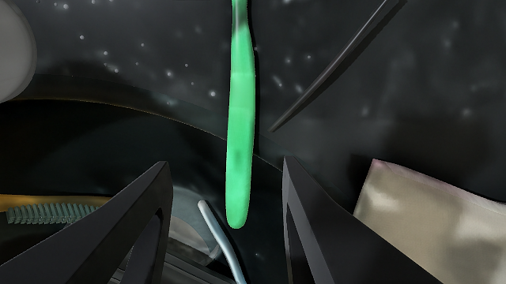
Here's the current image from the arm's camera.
Project the fingertip-to-spot at pixel column 317, row 47 vector onto the approach axis: how long is it? No need to be exact.
=> 4 inches
from the fingertips, is the green brush near column 245, row 69 under 4.3 inches away
Return a boolean.
=> True
How far to the side of the end effector does the spot at pixel column 178, row 170 lie? No need to be exact.
=> Left by 3 inches
